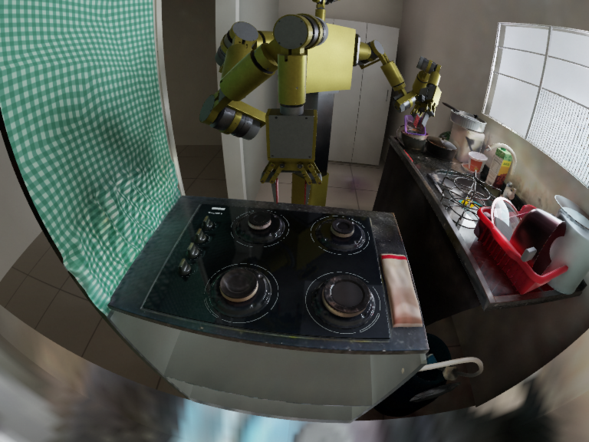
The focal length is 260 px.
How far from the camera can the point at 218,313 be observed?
1.882 ft

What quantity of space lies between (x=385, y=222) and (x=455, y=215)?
306 millimetres

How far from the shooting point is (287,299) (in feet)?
2.023

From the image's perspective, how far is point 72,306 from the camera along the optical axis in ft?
4.586

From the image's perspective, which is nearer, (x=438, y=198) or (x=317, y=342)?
(x=317, y=342)

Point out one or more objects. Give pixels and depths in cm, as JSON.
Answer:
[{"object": "red dish rack", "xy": [519, 268], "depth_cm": 54.8}, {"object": "beige dish towel", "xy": [397, 285], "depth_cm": 64.4}, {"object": "maroon pot", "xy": [539, 238], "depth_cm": 48.6}]

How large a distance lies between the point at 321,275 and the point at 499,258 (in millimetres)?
570

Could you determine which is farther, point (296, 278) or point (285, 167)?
point (296, 278)

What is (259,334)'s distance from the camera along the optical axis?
21.24 inches

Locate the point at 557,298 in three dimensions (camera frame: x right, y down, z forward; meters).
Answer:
(0.894, 0.264, 0.536)

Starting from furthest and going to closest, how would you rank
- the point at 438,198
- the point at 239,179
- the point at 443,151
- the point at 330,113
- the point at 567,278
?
1. the point at 239,179
2. the point at 443,151
3. the point at 330,113
4. the point at 438,198
5. the point at 567,278

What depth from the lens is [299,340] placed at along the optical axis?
0.533m

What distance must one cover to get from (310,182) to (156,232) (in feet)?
1.883

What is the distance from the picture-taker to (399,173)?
1403 mm

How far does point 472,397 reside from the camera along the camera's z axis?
103.3 centimetres

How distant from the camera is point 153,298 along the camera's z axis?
1.930 ft

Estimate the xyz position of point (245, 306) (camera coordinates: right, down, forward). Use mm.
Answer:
(-113, 199, 579)

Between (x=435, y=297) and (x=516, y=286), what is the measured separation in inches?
12.60
